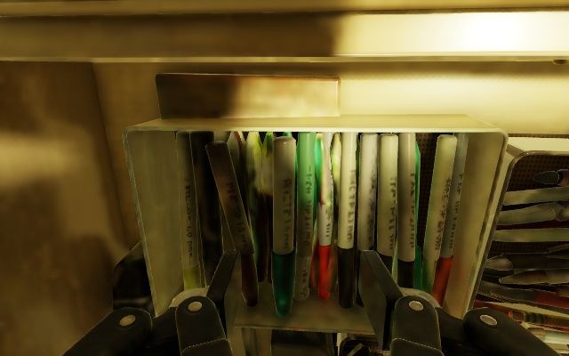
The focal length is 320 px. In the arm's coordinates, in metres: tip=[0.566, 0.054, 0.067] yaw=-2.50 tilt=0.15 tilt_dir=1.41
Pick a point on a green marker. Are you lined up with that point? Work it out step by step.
Green marker: at (282, 199)
Where the gripper would land: (306, 196)
Gap right in the image ~ -0.015 m
Gap up in the image ~ 0.006 m
Image right, in the arm's axes = (cos(yaw), sin(yaw)) = (cos(-2.50), sin(-2.50)) = (-0.801, -0.598)
Image up, in the arm's axes = (-sin(yaw), cos(yaw)) = (0.598, -0.801)
Move = gap right * image right + gap up * image up = -0.015 * (-0.801, -0.598) + 0.006 * (0.598, -0.801) = (0.016, 0.004) m
Target = tip + move = (0.566, 0.054) + (0.016, 0.004) = (0.582, 0.058) m
Length of the move = sqrt(0.016**2 + 0.004**2) = 0.016 m
Lined up (within 0.02 m)? 0.016 < 0.02, so yes
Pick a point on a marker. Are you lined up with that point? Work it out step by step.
Marker: at (386, 167)
Where the gripper would land: (306, 196)
Gap right in the image ~ 0.050 m
Gap up in the image ~ 0.028 m
Image right, in the arm's axes = (cos(yaw), sin(yaw)) = (cos(-2.50), sin(-2.50)) = (-0.801, -0.598)
Image up, in the arm's axes = (-sin(yaw), cos(yaw)) = (0.598, -0.801)
Move = gap right * image right + gap up * image up = 0.050 * (-0.801, -0.598) + 0.028 * (0.598, -0.801) = (-0.023, -0.052) m
Target = tip + move = (0.566, 0.054) + (-0.023, -0.052) = (0.543, 0.002) m
Length of the move = sqrt((-0.023)**2 + (-0.052)**2) = 0.057 m
Lined up (within 0.02 m)? 0.057 >= 0.02, so no
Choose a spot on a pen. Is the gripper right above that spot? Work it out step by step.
Pen: at (530, 238)
Where the gripper would land: (306, 196)
Gap right in the image ~ 0.149 m
Gap up in the image ~ -0.020 m
Image right, in the arm's axes = (cos(yaw), sin(yaw)) = (cos(-2.50), sin(-2.50)) = (-0.801, -0.598)
Image up, in the arm's axes = (-sin(yaw), cos(yaw)) = (0.598, -0.801)
Move = gap right * image right + gap up * image up = 0.149 * (-0.801, -0.598) + (-0.020) * (0.598, -0.801) = (-0.131, -0.073) m
Target = tip + move = (0.566, 0.054) + (-0.131, -0.073) = (0.435, -0.019) m
Length of the move = sqrt((-0.131)**2 + (-0.073)**2) = 0.150 m
Lined up (within 0.02 m)? 0.150 >= 0.02, so no
